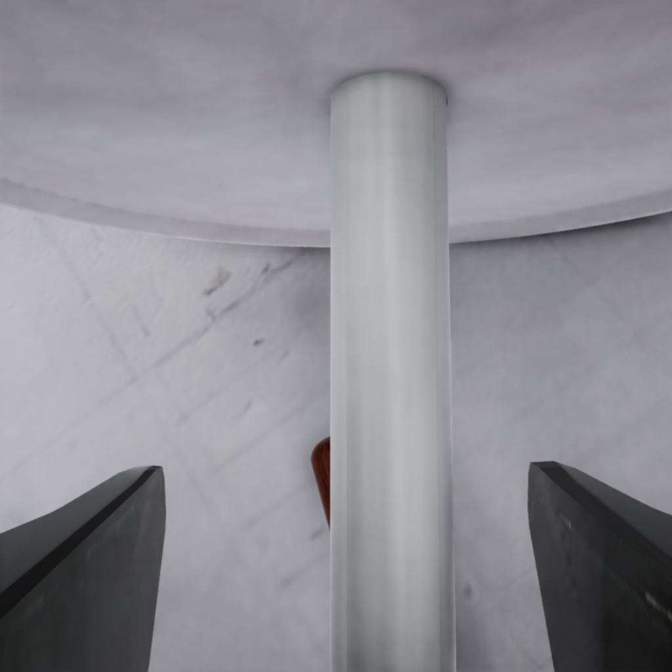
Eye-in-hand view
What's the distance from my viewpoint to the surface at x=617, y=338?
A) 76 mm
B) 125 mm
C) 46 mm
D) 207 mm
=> D)
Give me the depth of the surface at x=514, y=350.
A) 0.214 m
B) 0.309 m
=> A)
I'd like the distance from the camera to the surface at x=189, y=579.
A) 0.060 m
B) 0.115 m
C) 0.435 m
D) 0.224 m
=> D)
